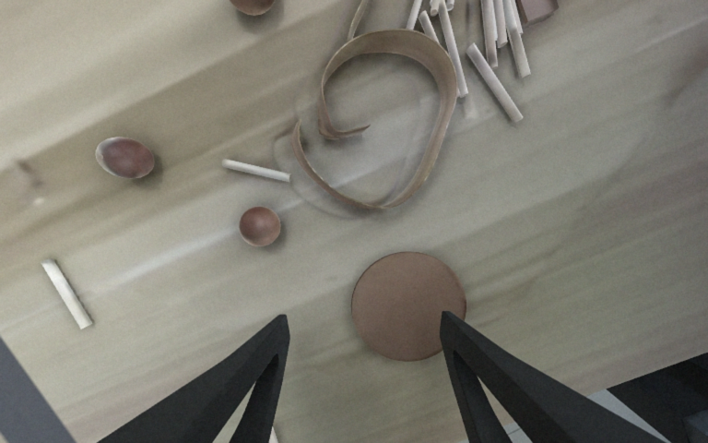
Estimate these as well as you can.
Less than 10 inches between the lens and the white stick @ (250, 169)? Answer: Yes.
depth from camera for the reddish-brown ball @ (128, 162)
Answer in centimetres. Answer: Approx. 13.0 centimetres.
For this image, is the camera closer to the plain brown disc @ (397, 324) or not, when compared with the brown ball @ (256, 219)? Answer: No.
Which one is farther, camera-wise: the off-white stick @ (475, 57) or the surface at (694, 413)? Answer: The surface at (694, 413).
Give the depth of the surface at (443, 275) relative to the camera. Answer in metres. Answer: Approx. 0.153 metres.
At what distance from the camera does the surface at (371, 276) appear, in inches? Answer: Approx. 6.1 inches.
